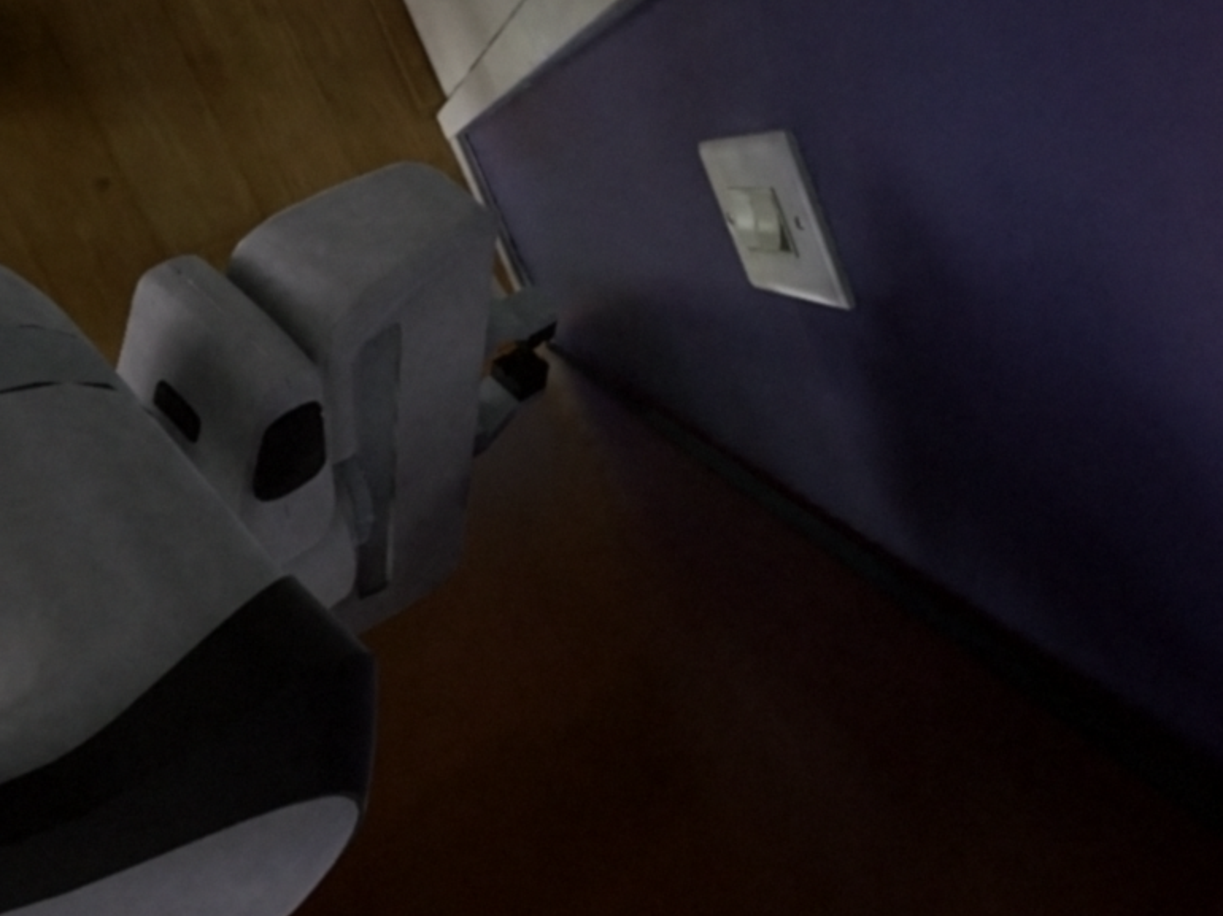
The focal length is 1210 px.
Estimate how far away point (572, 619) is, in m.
0.69
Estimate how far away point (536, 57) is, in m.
0.82
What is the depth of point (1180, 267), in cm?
29.2
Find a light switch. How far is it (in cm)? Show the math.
Position in the image: (769, 162)
Opposite edges: (743, 135), (804, 298)
Apparent size = √((804 − 743)² + (298 − 135)²) = 174 px
Actual size ≈ 7.8 cm
Depth = focal length × actual size ÷ apparent size = 1210 × 7.8 ÷ 174 = 54.2 cm
